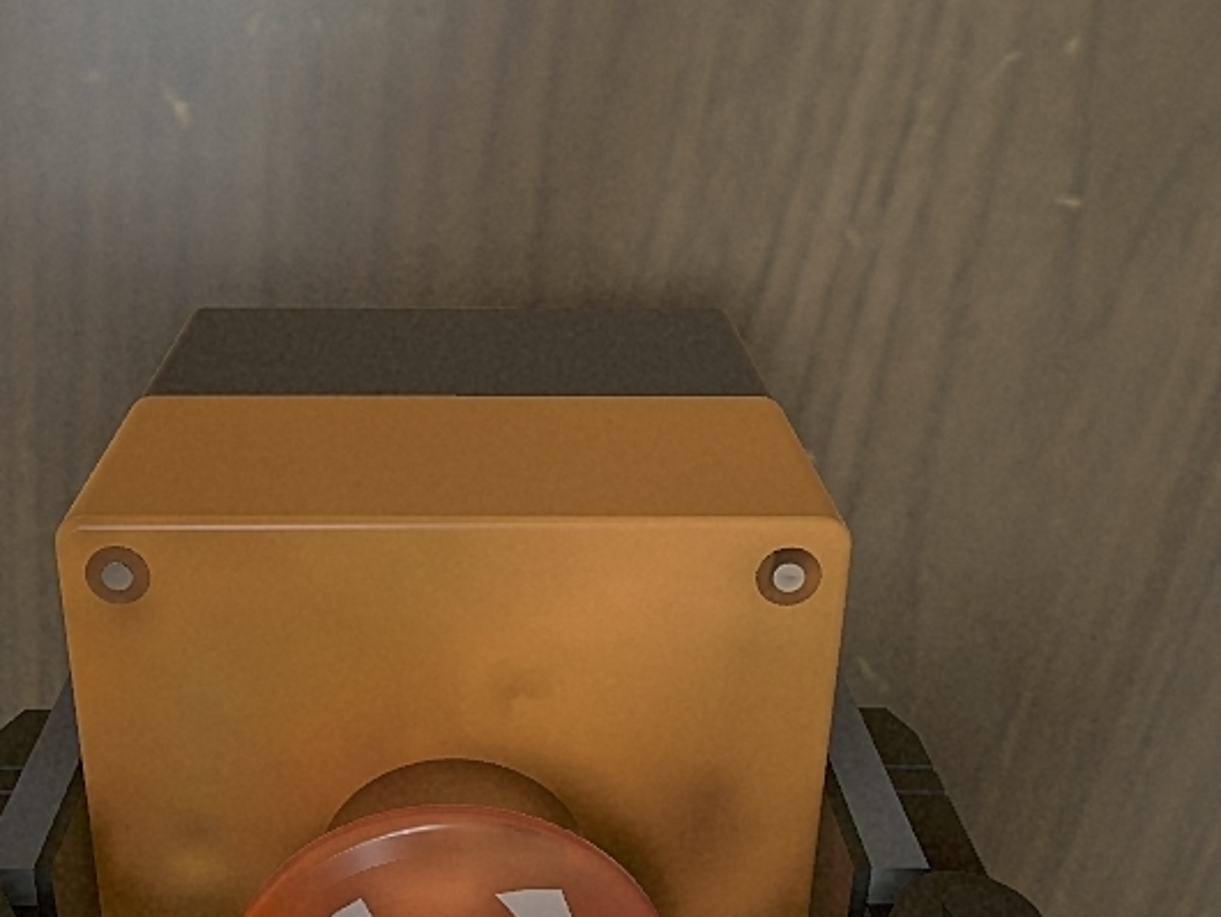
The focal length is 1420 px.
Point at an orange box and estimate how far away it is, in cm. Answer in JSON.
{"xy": [388, 855], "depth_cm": 11.6}
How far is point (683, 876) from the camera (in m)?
0.139
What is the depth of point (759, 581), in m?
0.126
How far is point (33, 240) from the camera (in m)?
0.210
